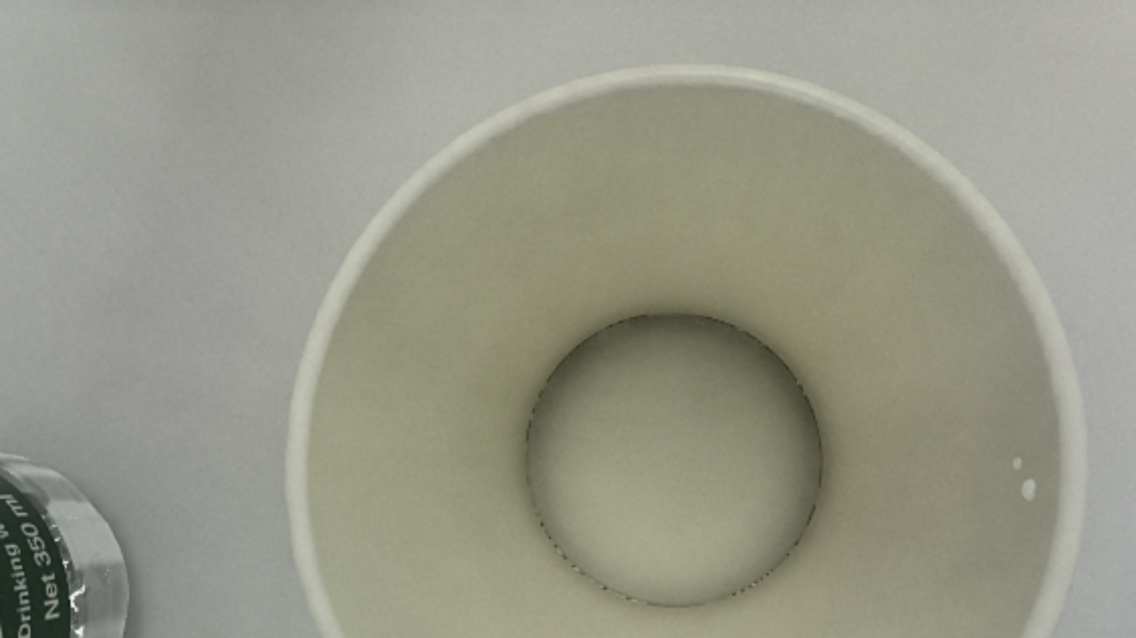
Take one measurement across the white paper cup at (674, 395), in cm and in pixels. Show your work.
True span ≈ 7.5 cm
Opposite edges: (292, 395), (1081, 395)
Apparent span = 1081 − 292 = 789 px
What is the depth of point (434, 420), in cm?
13.2
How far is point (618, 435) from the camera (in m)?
0.167
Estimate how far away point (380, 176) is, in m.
0.193
